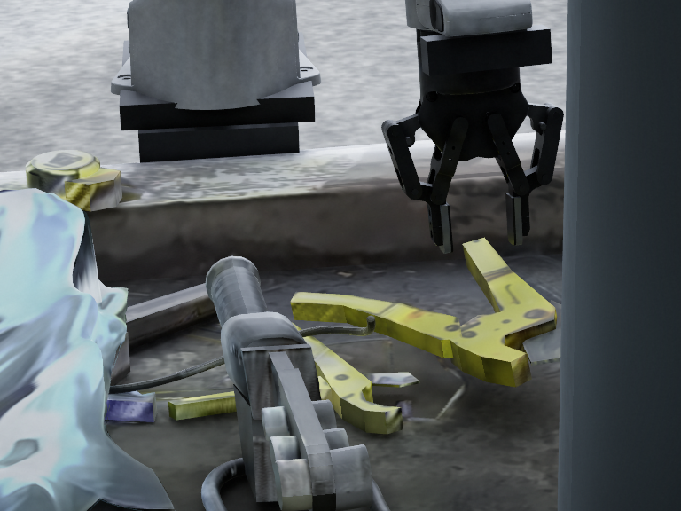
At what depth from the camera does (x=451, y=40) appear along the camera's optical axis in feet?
5.471

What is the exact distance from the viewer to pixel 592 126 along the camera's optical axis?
2.549 ft

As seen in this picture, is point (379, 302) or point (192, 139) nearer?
point (379, 302)

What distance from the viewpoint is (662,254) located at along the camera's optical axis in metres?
0.717

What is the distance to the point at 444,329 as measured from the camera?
1714 millimetres

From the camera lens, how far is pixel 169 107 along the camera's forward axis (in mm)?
2051

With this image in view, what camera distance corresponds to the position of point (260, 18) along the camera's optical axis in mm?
2048

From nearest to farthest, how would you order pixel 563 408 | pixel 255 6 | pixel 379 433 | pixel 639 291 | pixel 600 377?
pixel 639 291, pixel 600 377, pixel 563 408, pixel 379 433, pixel 255 6

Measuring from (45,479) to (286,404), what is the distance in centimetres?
19.4

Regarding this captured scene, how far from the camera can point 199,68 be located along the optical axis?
2.040 meters

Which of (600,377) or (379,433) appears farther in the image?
(379,433)

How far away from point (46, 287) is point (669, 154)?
40.83 inches

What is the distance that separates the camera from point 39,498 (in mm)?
1536

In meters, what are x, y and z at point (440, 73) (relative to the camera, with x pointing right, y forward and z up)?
(0.071, 1.671, 0.130)

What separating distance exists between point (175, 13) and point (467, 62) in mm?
437

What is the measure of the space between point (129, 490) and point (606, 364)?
2.775 ft

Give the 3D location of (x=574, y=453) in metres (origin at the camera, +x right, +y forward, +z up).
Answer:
(0.084, 0.844, -0.071)
